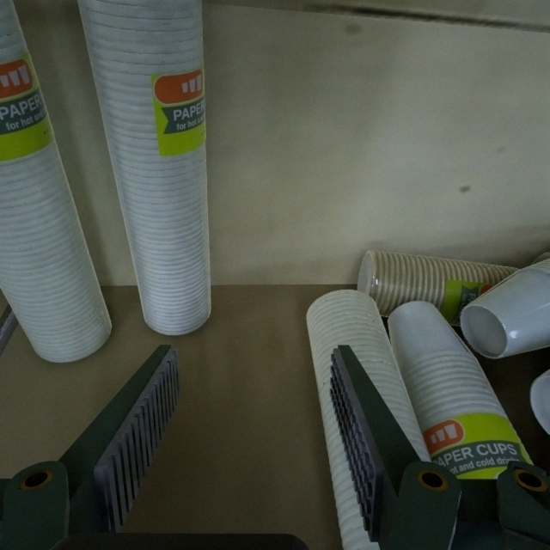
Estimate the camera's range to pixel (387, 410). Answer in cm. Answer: 10.9
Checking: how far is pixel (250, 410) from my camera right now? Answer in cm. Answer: 24.4
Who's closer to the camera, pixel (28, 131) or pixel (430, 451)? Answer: pixel (28, 131)
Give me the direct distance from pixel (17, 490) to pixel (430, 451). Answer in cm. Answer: 18.9
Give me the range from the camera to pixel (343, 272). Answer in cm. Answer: 33.5
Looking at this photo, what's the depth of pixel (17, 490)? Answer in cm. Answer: 7.5
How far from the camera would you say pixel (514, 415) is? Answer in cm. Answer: 25.6
